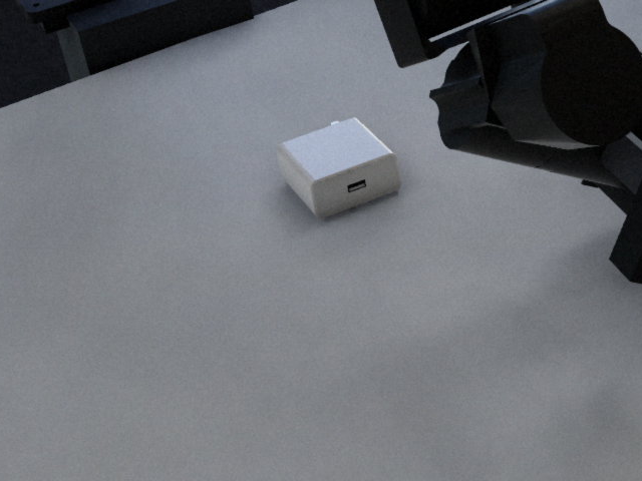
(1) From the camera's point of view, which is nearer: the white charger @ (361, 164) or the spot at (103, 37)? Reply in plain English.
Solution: I'd say the white charger @ (361, 164).
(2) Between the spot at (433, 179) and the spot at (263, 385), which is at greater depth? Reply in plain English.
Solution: The spot at (433, 179) is the farther one.
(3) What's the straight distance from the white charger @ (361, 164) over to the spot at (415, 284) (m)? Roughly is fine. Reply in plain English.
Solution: Straight line: 0.10m.
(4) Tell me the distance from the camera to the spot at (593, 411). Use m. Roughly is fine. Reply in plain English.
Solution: The camera is 0.74m from the spot at (593, 411).
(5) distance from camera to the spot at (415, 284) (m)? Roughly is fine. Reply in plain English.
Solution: 0.86m or so.
